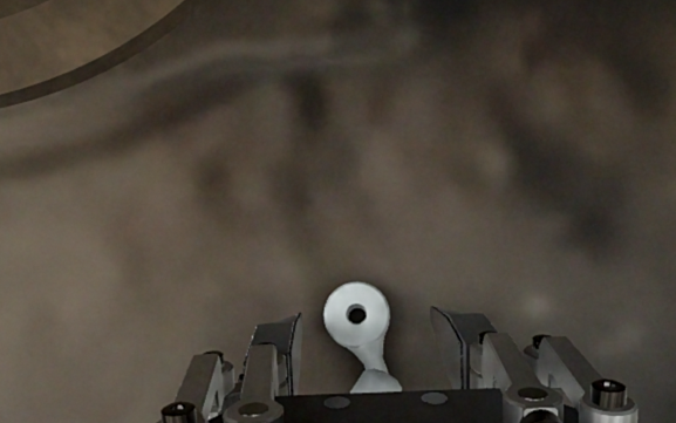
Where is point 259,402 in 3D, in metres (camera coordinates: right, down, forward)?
(-0.015, 0.036, 0.126)

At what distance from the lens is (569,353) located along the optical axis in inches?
5.66

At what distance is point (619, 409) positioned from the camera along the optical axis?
0.116 meters

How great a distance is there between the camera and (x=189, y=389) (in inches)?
5.28

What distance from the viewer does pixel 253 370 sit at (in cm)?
14.2

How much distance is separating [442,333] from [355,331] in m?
0.034

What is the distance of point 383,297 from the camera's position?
0.234 m

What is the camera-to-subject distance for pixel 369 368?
228 millimetres

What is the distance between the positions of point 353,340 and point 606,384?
0.118 metres

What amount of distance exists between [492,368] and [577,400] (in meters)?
0.024

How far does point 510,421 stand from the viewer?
4.82 inches

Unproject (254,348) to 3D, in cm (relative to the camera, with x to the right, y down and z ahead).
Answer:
(-1.9, 3.2, 15.6)

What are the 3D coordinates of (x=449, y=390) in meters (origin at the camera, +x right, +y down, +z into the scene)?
(0.024, 0.038, 0.143)

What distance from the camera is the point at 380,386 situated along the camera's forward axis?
22.2cm

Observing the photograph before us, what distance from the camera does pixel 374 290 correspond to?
0.767ft

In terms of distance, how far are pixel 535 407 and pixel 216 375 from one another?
0.225ft
